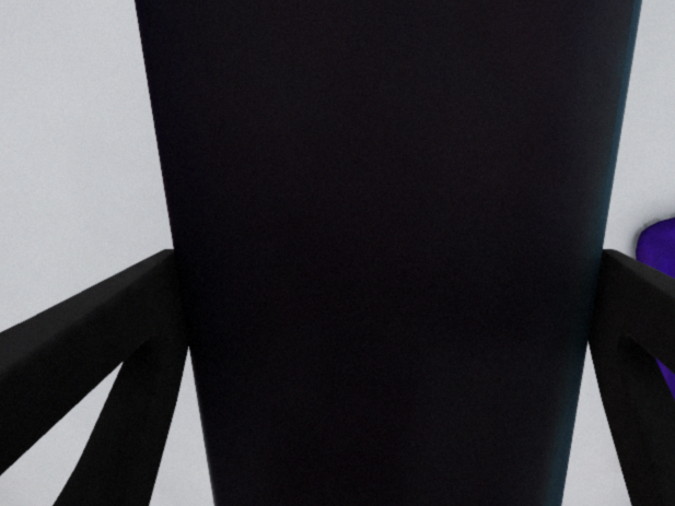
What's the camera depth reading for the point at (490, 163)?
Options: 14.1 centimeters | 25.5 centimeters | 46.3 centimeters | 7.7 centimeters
7.7 centimeters
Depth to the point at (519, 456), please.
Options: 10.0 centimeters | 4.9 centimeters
10.0 centimeters
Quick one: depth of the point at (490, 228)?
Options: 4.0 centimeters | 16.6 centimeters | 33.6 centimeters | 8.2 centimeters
8.2 centimeters
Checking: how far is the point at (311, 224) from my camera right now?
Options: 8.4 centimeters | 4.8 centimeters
8.4 centimeters
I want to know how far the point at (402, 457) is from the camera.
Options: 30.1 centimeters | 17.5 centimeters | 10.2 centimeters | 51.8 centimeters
10.2 centimeters
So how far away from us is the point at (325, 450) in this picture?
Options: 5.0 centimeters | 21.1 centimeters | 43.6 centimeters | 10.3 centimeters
10.3 centimeters
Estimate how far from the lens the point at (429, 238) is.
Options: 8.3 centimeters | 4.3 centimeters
8.3 centimeters
